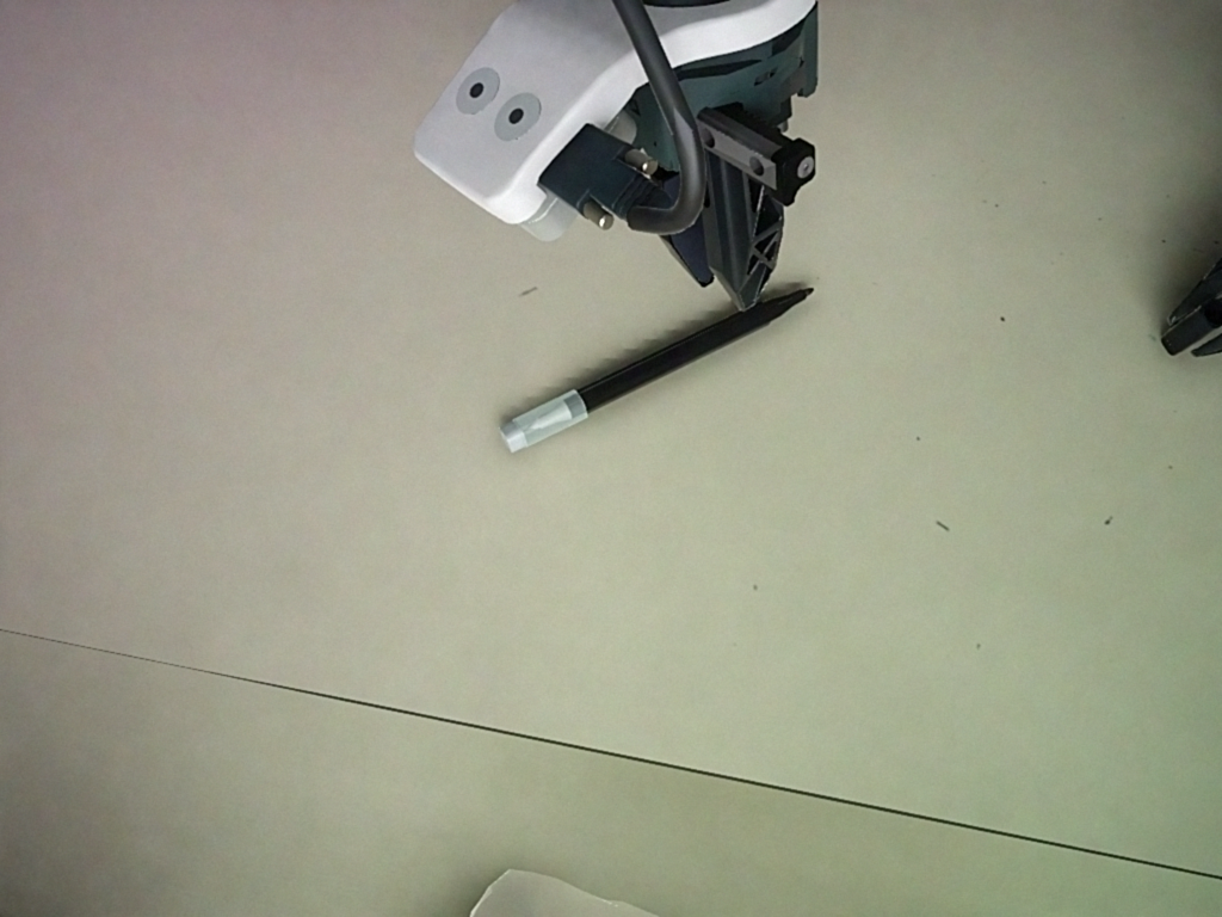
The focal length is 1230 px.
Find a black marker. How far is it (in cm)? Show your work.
Pixel: (735, 331)
Edge pixels: (583, 401), (813, 289)
Apparent span = √((813 − 583)² + (401 − 289)²) = 256 px
Actual span ≈ 10.5 cm
Depth = focal length × actual span ÷ apparent span = 1230 × 10.5 ÷ 256 = 50.4 cm
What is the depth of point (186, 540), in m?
0.465
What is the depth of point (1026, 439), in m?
0.492
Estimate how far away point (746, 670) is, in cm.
46.2
